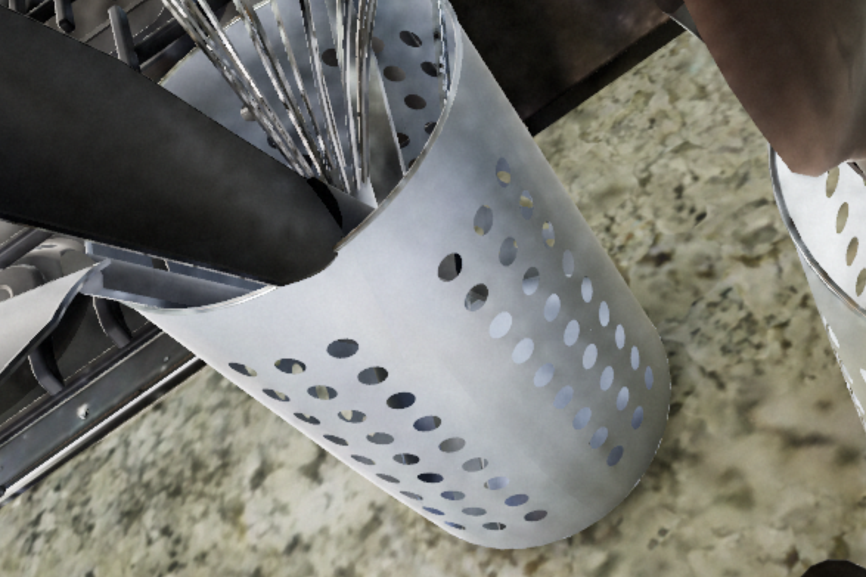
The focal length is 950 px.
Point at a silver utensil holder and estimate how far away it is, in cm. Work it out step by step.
Position in the image: (537, 362)
Endpoints: (330, 452), (554, 171)
Span in pixels = √((554 - 330)² + (452 - 171)²) = 359 px
Physical span ≈ 10.8 cm
Depth = focal length × physical span / span in pixels = 950 × 10.8 / 359 = 28.6 cm
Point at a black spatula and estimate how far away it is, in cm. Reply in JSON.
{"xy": [67, 109], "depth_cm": 17.1}
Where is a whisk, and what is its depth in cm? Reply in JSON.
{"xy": [360, 185], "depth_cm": 28.9}
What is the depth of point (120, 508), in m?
0.450
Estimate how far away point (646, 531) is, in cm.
33.5
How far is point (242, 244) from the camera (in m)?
0.179
